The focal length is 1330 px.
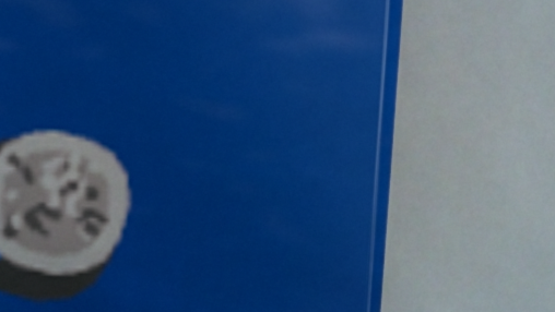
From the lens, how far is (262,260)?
0.12 m

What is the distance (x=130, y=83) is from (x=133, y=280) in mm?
18

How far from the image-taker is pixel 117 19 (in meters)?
0.11

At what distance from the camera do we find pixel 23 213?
0.12 meters

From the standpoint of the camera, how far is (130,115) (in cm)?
11.4

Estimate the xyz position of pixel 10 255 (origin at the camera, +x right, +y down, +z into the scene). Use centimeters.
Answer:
(-2.3, 0.9, 11.5)

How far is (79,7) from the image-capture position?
0.368ft

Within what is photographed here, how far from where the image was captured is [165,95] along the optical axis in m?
0.11

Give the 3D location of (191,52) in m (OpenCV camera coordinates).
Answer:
(-0.007, -0.009, 0.114)

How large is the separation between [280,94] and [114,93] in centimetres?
1.4

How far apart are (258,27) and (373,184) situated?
1.7 centimetres

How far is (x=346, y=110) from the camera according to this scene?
0.381ft

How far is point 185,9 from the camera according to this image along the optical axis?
0.371 ft

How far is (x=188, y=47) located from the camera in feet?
0.37

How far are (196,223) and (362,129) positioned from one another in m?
0.02

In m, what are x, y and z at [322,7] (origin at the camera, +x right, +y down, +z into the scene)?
(0.004, -0.013, 0.114)

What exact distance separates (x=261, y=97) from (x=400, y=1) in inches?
0.57
